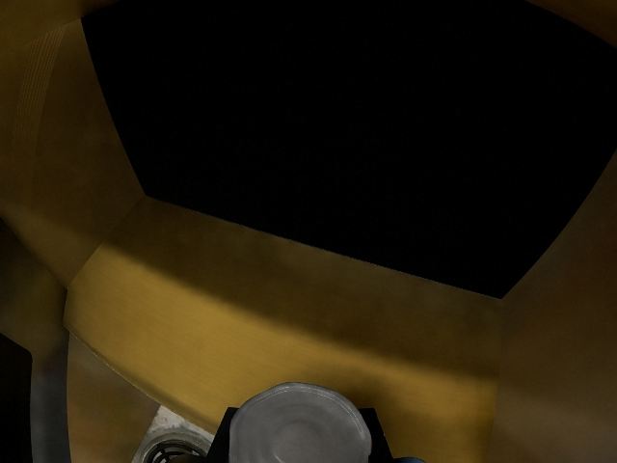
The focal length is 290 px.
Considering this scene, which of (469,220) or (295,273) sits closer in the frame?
(469,220)

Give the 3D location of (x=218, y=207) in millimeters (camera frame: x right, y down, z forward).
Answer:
(-67, -18, 208)

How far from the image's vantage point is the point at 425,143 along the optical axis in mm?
115

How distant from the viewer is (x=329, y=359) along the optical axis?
0.148 meters

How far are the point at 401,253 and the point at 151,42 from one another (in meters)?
0.192

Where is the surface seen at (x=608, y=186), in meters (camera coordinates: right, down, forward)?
(0.130, -0.019, 0.076)

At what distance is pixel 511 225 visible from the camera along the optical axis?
0.125m

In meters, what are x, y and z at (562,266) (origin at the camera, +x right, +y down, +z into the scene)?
(0.127, 0.018, 0.105)

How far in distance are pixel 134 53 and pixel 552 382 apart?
274 mm

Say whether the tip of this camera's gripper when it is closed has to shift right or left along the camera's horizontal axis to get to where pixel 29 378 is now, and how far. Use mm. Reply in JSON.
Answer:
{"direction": "left", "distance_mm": 161}

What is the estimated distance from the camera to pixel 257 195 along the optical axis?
0.595 ft

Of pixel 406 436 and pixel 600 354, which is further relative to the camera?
pixel 406 436

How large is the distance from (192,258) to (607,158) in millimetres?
248

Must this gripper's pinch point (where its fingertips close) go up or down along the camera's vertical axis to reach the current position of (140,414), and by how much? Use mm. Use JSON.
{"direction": "down", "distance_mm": 160}

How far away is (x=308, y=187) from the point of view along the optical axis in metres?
0.161

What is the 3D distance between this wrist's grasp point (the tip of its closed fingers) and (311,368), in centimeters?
5.0

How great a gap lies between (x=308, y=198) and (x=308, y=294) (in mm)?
58

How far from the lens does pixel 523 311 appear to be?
13.2 cm

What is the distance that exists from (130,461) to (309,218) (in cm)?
41.5

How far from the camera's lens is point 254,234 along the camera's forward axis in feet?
0.676

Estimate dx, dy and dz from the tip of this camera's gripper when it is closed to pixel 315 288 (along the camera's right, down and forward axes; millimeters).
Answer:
(8, -41, 83)

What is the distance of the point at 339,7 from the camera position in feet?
0.279

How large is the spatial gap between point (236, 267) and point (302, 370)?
0.081m

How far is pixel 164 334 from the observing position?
0.507 ft
